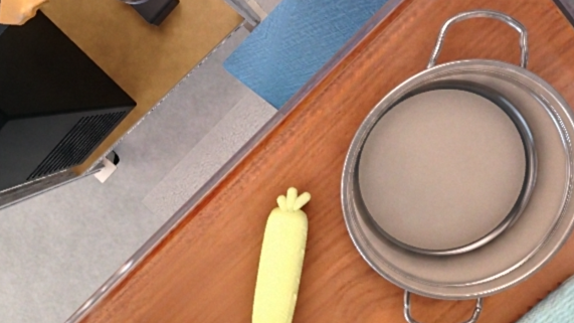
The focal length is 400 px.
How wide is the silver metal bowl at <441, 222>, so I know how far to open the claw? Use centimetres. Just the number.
10.0
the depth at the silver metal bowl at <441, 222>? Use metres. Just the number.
0.195
